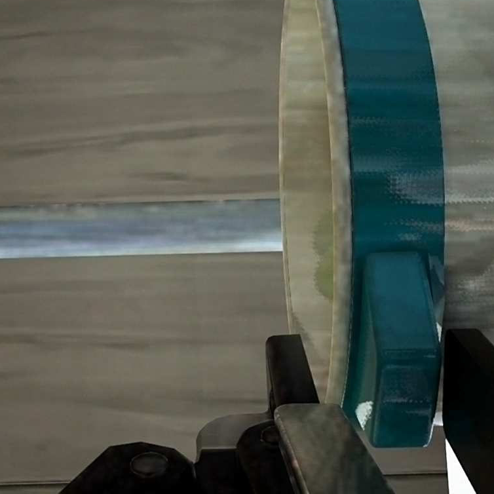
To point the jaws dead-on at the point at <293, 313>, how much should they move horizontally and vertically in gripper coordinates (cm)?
0.3cm left, 2.7cm down
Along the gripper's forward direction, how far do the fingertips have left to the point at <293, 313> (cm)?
10.6cm
